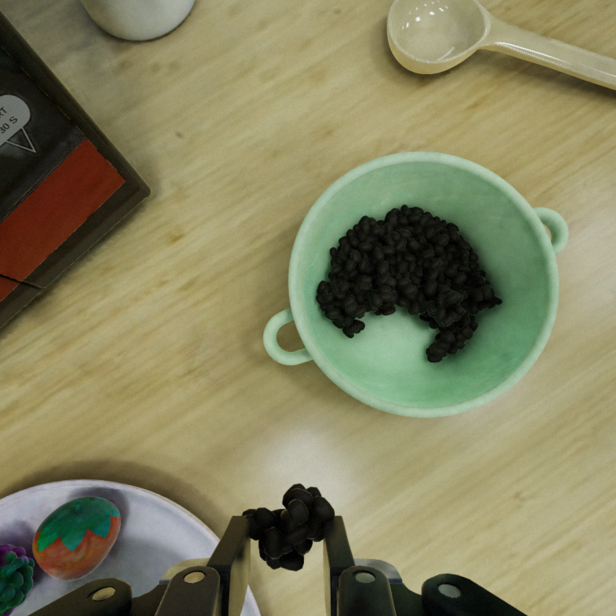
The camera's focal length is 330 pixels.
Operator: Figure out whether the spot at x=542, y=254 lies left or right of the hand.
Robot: To bring the tool in line with the spot at x=542, y=254, nudge it right.
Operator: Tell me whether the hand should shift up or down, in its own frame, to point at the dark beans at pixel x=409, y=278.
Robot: To aim directly at the dark beans at pixel x=409, y=278, the end effector must shift, in its own frame, up.
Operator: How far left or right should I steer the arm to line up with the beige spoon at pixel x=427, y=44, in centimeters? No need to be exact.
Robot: I need to move sideways to line up with the beige spoon at pixel x=427, y=44, and the move is 10 cm to the right.
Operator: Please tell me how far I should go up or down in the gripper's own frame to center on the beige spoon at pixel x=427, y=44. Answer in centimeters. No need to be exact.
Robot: For the arm to point straight at the beige spoon at pixel x=427, y=44, its up/down shift in the end effector's frame is 32 cm up.
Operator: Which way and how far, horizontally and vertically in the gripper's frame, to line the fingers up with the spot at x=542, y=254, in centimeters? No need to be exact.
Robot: The alignment correction needed for the spot at x=542, y=254 in the gripper's frame is 15 cm to the right and 13 cm up.
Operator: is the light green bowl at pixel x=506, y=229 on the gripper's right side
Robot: yes
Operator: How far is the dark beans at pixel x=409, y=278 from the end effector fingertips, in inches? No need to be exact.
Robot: From the end effector fingertips to the dark beans at pixel x=409, y=278 it is 7 in.
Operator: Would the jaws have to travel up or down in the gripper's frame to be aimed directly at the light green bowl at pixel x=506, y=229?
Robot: For pointing at the light green bowl at pixel x=506, y=229, the required vertical shift in gripper coordinates is up.
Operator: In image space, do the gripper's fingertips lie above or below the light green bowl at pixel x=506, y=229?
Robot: The gripper's fingertips appear below the light green bowl at pixel x=506, y=229 in the picture.
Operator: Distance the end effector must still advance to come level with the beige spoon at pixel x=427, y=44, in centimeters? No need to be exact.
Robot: To be level with the beige spoon at pixel x=427, y=44, the gripper must still advance 10 cm.
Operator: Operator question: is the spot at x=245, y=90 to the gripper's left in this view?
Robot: yes
